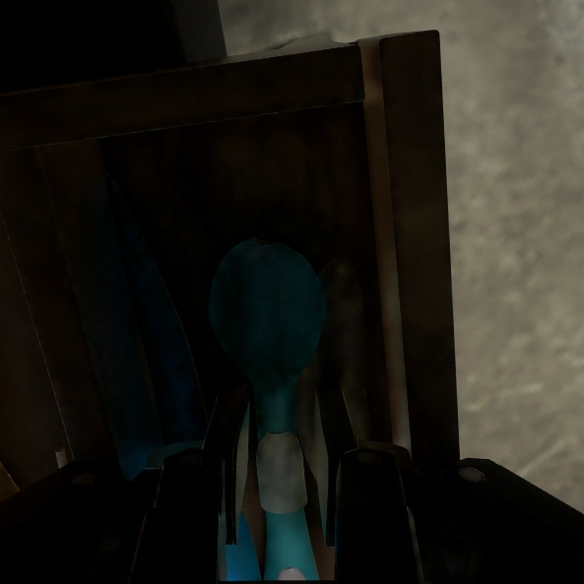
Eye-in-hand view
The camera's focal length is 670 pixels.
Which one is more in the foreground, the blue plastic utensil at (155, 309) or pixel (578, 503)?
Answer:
blue plastic utensil at (155, 309)
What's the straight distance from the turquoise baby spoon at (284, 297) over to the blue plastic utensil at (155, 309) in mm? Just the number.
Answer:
31
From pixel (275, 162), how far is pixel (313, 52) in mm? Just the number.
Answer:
48
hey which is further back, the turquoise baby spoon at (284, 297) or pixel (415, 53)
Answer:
turquoise baby spoon at (284, 297)
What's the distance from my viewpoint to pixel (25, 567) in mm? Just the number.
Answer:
117
